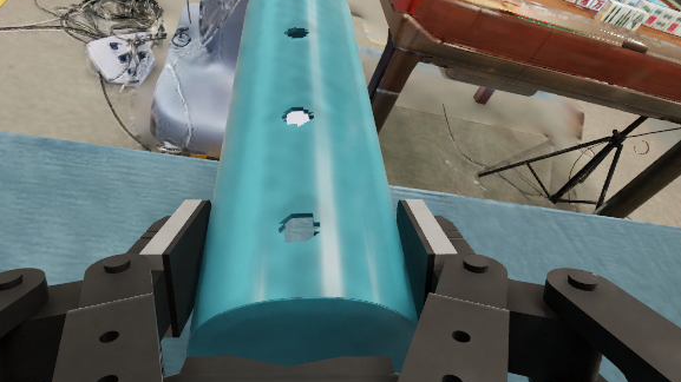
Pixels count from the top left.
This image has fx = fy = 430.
**The teal half-cylinder holder at (241, 276) is how far from the camera? Reply in plain English.**
In camera coordinates, the teal half-cylinder holder at (241, 276) has a depth of 3.4 inches.

**Say the depth of point (486, 80). Reply in plain English.**
The picture puts point (486, 80) at a depth of 51.5 inches.

**Determine the distance from point (453, 119) to the teal half-cylinder holder at (241, 276). Reply in plain English.**
The vector from point (453, 119) to the teal half-cylinder holder at (241, 276) has a length of 79.1 inches.

